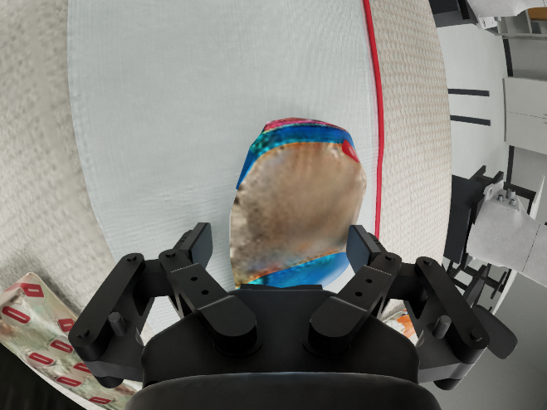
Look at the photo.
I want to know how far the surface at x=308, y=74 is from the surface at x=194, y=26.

8.6 cm

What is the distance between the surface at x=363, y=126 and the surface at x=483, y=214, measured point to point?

39.2 cm

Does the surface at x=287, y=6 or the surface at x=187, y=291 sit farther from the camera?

the surface at x=287, y=6

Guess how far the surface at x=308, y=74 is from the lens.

16.0 cm

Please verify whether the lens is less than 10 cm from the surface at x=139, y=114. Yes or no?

no

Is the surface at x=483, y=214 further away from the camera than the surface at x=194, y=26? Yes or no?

yes

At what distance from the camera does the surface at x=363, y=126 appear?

19.2 cm

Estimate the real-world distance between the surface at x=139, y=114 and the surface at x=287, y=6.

12.6 cm

